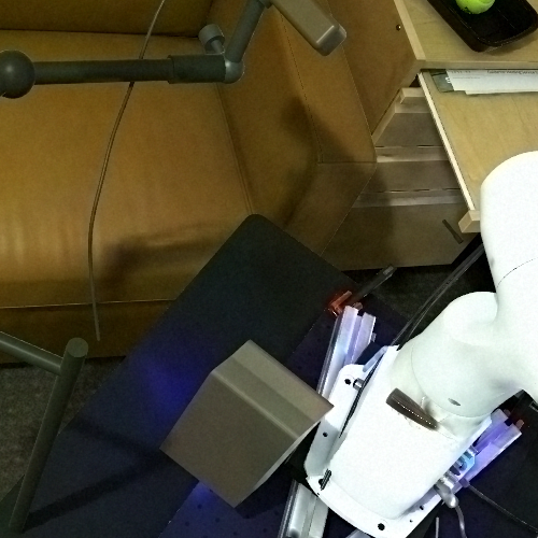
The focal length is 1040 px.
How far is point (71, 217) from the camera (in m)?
1.689
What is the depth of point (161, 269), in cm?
173.9
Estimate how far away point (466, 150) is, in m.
1.636
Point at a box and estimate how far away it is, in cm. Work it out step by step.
Location: (256, 426)
Edges: (199, 389), (285, 458)
Span in the image = √((285 − 199)² + (458 − 389)²) = 110 px
Real span ≈ 10.9 cm
Depth = focal length × real span ÷ span in the image = 1040 × 10.9 ÷ 110 = 103.1 cm
